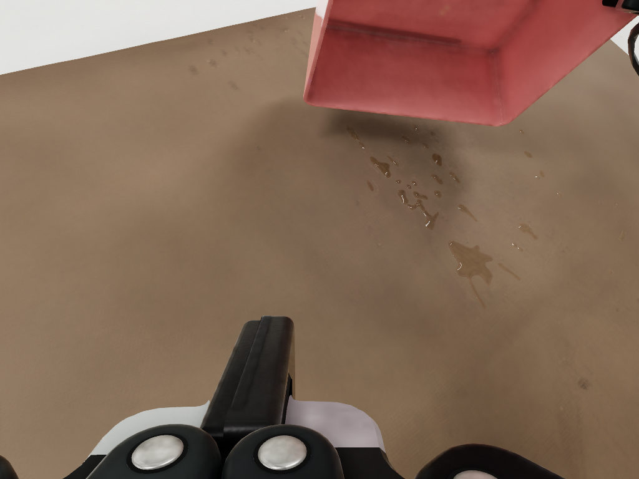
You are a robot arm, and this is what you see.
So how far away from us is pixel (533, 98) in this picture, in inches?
17.0in.

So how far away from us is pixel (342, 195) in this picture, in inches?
18.4in.

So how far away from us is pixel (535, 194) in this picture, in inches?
21.3in.

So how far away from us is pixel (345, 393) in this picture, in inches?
14.5in.

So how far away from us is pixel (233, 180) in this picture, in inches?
17.4in.

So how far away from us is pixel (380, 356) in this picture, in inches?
15.4in.

